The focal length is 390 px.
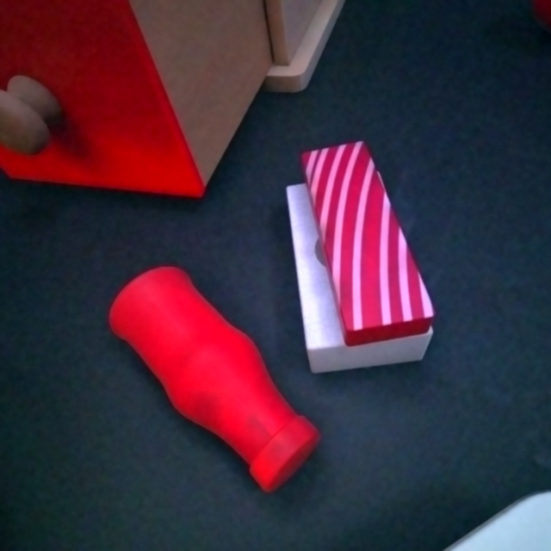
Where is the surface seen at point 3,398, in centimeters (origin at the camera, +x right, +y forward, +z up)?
(-10.1, 14.3, -4.5)

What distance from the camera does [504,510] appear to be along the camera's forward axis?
7.6 cm

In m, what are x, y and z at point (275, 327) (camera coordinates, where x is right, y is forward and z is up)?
(0.000, 0.142, -0.019)

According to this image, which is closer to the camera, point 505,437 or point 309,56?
point 505,437

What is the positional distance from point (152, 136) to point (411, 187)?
0.365 ft

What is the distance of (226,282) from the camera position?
6.19 inches

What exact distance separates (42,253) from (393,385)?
16.6 centimetres

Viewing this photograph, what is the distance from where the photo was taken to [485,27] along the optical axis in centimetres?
23.7

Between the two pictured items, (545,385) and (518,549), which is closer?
(518,549)

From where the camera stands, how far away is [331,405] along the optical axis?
12.3 centimetres

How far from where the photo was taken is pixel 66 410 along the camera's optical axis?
0.447ft

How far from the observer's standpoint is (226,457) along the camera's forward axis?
11.9cm

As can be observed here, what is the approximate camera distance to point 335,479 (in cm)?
11.2

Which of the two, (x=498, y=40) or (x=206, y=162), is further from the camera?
(x=498, y=40)

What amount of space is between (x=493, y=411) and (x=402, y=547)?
0.046 m

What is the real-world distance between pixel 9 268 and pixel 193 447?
0.128 meters

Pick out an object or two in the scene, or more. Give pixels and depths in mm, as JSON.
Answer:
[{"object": "striped block", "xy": [373, 237], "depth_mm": 117}, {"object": "red toy", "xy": [203, 350], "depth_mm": 109}]

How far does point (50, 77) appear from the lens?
0.453 feet
